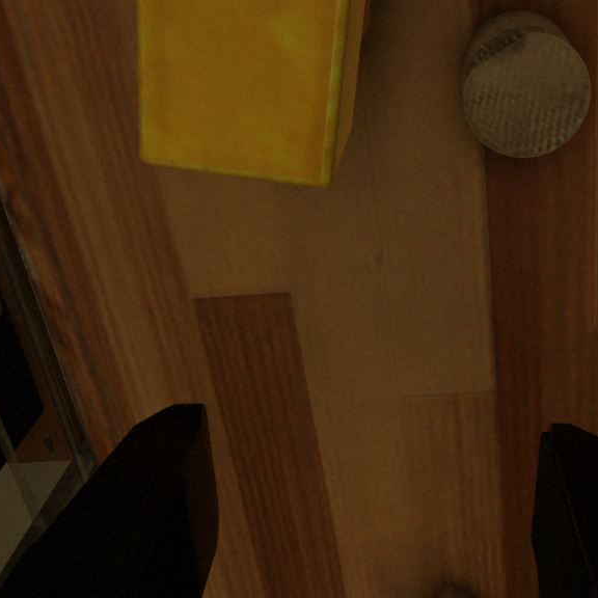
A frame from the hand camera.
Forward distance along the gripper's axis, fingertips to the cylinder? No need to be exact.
8cm
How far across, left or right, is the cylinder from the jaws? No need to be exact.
3cm right
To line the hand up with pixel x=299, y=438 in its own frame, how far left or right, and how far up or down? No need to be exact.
3cm left, 8cm down
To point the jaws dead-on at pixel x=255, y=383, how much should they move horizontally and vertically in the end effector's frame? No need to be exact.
4cm left, 6cm down
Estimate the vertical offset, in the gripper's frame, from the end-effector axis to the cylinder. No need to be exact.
4cm up
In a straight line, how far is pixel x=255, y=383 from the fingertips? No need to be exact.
13cm
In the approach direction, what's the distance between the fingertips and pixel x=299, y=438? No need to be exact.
11cm
